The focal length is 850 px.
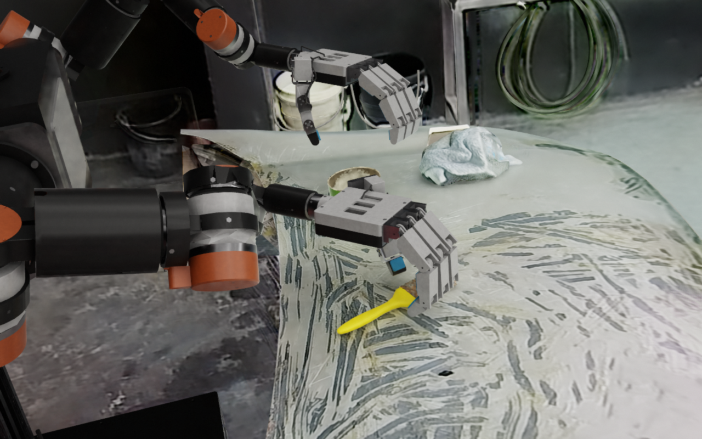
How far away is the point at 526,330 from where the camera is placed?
4.022ft

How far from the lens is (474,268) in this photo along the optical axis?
136.8 cm

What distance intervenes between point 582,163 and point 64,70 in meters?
1.007

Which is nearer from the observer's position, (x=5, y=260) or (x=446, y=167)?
(x=5, y=260)

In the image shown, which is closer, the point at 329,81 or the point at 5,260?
the point at 5,260

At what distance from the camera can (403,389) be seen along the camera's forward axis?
3.794 ft

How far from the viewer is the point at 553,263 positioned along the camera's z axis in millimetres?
1356

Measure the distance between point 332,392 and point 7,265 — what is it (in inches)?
17.99

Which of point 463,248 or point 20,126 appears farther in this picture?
point 463,248

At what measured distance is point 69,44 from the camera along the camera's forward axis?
1.738 meters

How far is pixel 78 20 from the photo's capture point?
172.6 cm

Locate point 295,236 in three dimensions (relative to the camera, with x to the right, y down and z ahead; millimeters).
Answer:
(-100, 30, 1538)

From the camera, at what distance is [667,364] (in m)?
1.144

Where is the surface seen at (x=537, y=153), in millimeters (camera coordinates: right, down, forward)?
(383, -134, 1735)

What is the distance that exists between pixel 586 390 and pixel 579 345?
8.8 cm

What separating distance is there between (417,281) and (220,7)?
775 mm

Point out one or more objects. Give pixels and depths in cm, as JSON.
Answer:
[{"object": "yellow handled paint brush", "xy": [403, 298], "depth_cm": 130.5}]

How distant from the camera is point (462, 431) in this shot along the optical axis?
1.083 metres
